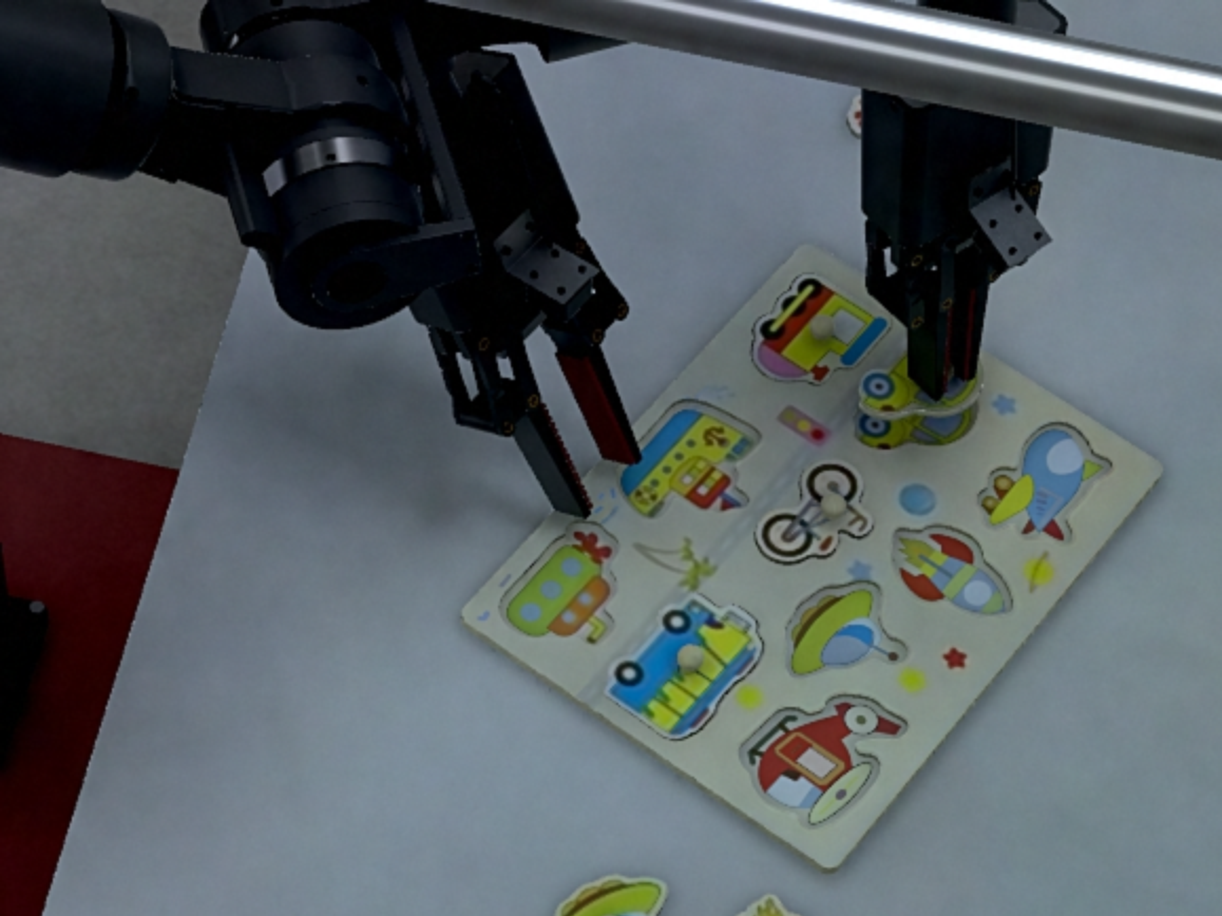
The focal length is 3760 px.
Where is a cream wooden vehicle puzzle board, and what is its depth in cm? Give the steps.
Pixel: (942, 537)
Edges: (647, 409), (987, 689)
Apparent size = √((987 − 647)² + (689 − 409)²) = 440 px
Actual size ≈ 23.0 cm
Distance = focal length × actual size / apparent size = 3760 × 23.0 / 440 = 196.5 cm
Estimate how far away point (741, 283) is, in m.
1.975
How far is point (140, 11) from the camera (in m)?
2.982
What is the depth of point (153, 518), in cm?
269.6
